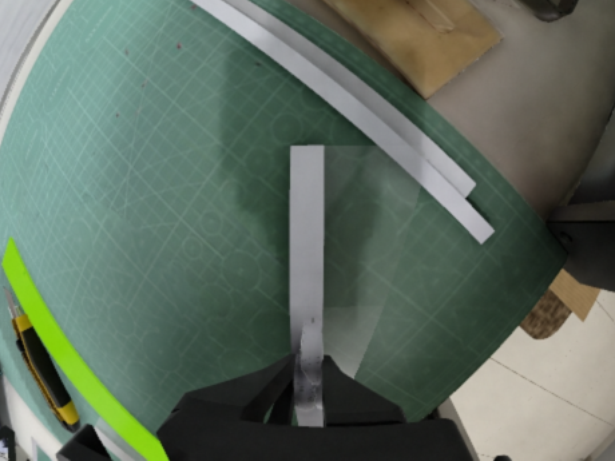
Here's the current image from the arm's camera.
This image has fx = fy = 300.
Query: I need to point straight at the light-brown rectangular block at (420,36). How much left/right, how much up/down, in centimetres?
Result: 6.0 right and 17.0 up
Query: I need to point straight at the lime-green strip at (70,358). How much left/right, how much up/down, in centimetres?
Result: 23.0 left and 6.6 down
Query: What's the forward offset of the lime-green strip at (70,358) from the fingertips along the tool axis, in centimetres?
Result: 3.3
